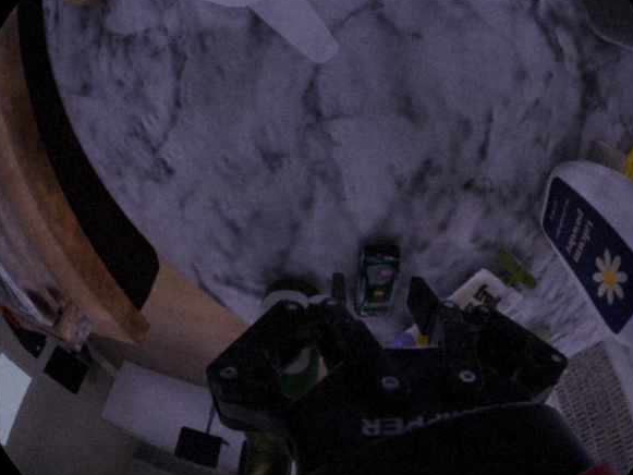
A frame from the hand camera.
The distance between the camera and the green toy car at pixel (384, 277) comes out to 6.4 inches.
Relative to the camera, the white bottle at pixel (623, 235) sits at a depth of 2.4 inches.
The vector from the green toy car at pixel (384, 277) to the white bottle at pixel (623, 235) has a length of 5.6 inches.
